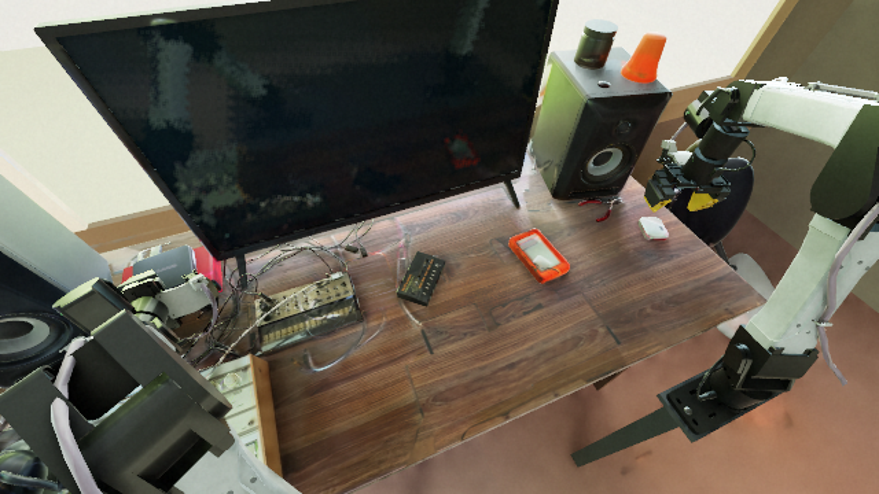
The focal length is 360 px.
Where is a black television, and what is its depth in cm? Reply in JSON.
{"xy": [437, 78], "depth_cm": 63.2}
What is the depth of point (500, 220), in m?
0.876
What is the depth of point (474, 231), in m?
0.853
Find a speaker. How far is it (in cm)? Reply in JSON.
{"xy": [573, 111], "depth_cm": 76.1}
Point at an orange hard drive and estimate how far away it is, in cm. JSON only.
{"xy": [548, 260], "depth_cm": 77.8}
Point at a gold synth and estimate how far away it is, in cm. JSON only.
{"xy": [316, 316], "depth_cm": 68.3}
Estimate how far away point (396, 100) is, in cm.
63.2
